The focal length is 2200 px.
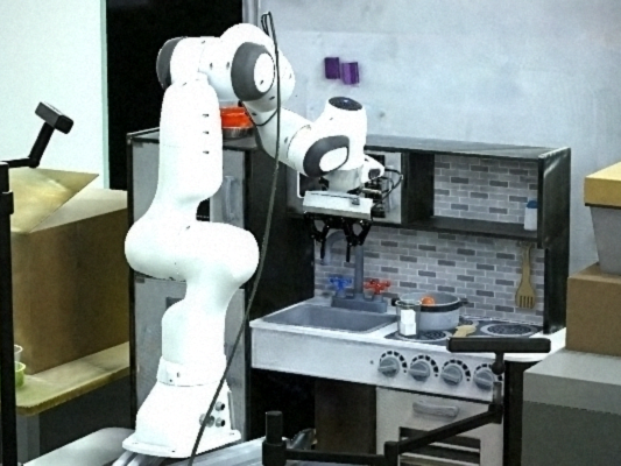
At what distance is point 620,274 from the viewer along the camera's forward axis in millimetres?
3505

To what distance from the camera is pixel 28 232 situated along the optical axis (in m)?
4.755

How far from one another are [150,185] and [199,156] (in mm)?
873

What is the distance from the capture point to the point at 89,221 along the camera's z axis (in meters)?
4.940

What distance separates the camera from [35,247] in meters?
4.779

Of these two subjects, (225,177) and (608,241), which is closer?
(608,241)

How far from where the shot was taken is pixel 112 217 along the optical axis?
5016 mm

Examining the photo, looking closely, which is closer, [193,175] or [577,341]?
[577,341]

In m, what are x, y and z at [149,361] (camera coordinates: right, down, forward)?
(-0.347, 0.278, 4.746)

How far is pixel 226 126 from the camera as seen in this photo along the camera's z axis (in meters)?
4.645

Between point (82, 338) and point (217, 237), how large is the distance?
3.983ft

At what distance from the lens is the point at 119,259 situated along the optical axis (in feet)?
16.583

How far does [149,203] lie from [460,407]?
81.7cm

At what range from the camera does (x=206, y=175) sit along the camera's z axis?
3.822 meters

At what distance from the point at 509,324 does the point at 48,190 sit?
110.2 cm

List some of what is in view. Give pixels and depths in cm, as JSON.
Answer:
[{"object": "grey bin", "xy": [619, 249], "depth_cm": 349.7}, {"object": "faucet", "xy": [360, 281], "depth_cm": 468.9}, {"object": "sink basin", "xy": [341, 323], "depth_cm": 469.3}, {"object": "carton", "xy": [619, 318], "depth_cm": 346.7}]

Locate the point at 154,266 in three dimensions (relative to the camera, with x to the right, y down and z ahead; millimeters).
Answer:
(-276, 59, 3876)

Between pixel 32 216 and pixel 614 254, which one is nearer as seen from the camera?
pixel 614 254
